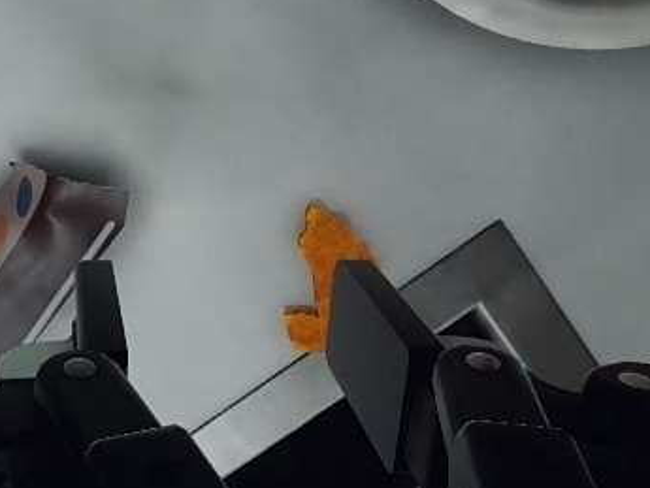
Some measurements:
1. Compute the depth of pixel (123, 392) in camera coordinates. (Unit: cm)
Maybe 11.6 centimeters.
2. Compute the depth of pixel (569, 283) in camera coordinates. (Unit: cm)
Maybe 27.2 centimeters.
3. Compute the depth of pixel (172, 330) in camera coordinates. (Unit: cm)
Maybe 24.4 centimeters.
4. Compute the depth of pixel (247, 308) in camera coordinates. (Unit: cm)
Maybe 24.8 centimeters.
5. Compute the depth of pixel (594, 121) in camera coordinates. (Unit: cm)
Maybe 25.5 centimeters.
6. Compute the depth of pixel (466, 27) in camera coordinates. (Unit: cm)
Maybe 23.6 centimeters.
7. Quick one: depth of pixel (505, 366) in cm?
Roughly 13.6 centimeters.
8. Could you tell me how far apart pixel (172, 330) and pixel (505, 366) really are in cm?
12.6 centimeters or so.
